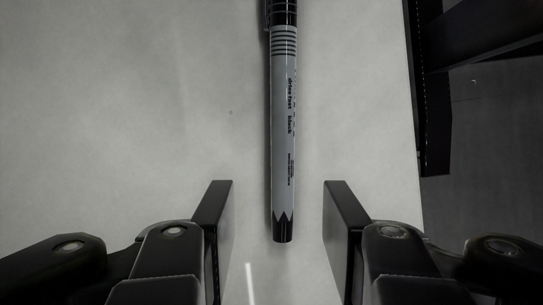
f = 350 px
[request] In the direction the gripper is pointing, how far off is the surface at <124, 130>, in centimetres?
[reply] 4.1 cm
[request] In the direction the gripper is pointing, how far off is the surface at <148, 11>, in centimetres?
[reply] 5.0 cm
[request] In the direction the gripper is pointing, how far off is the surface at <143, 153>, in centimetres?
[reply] 3.9 cm
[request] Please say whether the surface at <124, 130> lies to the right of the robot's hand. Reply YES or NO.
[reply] NO
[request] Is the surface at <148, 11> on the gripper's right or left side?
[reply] left
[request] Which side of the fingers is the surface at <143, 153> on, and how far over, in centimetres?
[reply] 5.9 cm left
